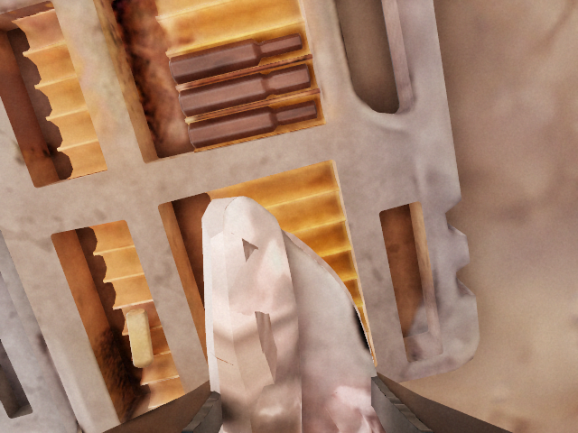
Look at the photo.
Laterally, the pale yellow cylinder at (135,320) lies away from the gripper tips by 7.2 centimetres to the left.
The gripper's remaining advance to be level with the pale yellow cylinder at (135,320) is 4.4 centimetres.
